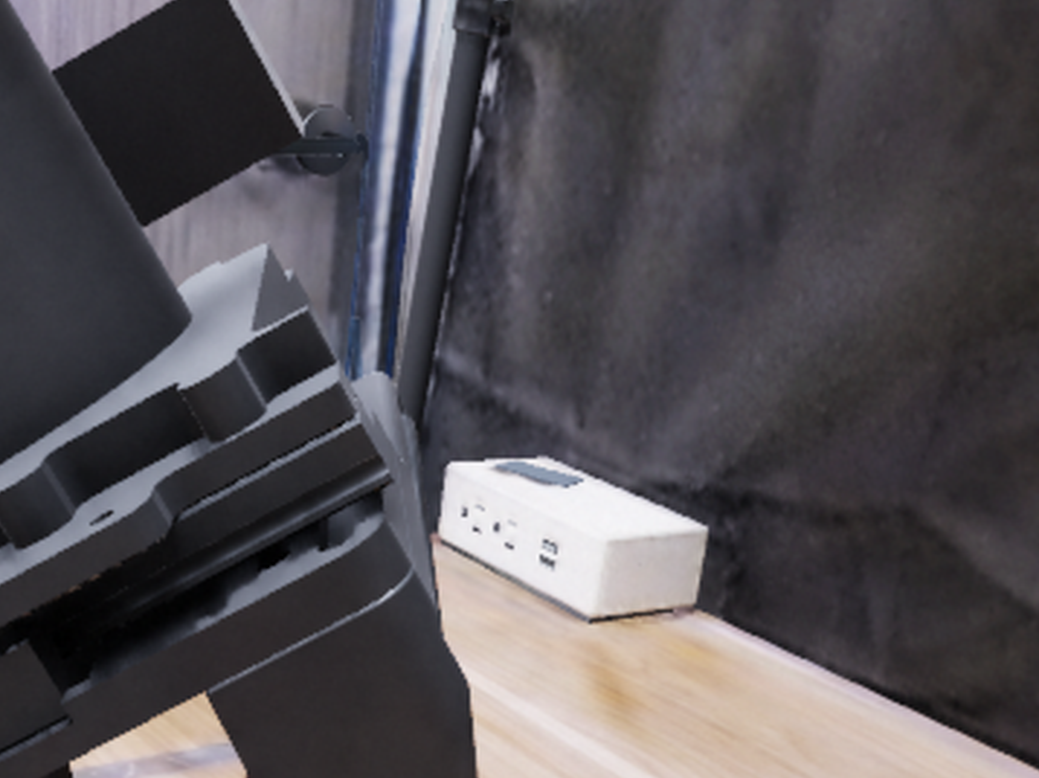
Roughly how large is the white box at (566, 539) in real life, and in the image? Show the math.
Physical size ≈ 15.3 cm
Opposite edges: (444, 487), (696, 595)
Size in pixels = √((696 - 444)² + (595 - 487)²) = 274 px
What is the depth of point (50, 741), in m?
0.155
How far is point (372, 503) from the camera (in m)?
0.160
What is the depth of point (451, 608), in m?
0.918
